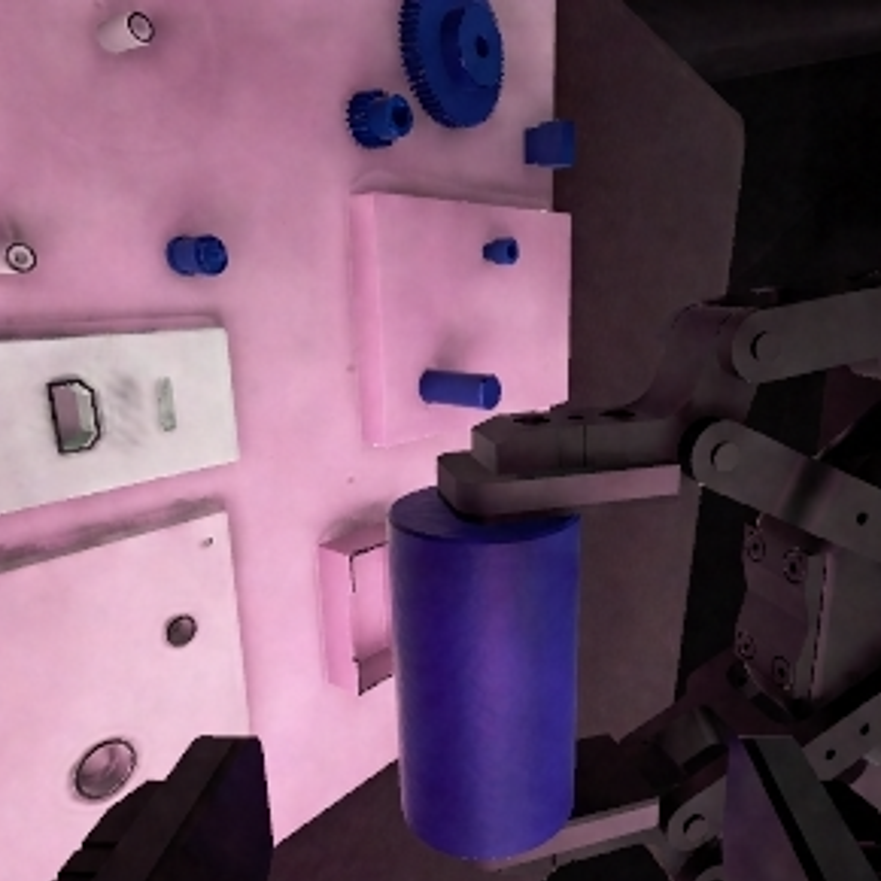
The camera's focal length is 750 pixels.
Compared with the fingertips, the blue cylinder at pixel (484,393) sits off to the side by 0.014 metres to the left.
The blue disc at pixel (445,80) appears at a camera distance of 0.325 metres.
Horizontally, the blue disc at pixel (445,80) is offset from the gripper to the left.
Distance from the claw tips to the small blue peg at pixel (211,250) is estimated at 0.212 metres.
Right now, the large blue cylinder at pixel (475,672) is 0.024 metres from the gripper tips.
For a straight-on approach to the spot at (293,195), shift the end effector 0.084 metres to the left and 0.092 metres up.
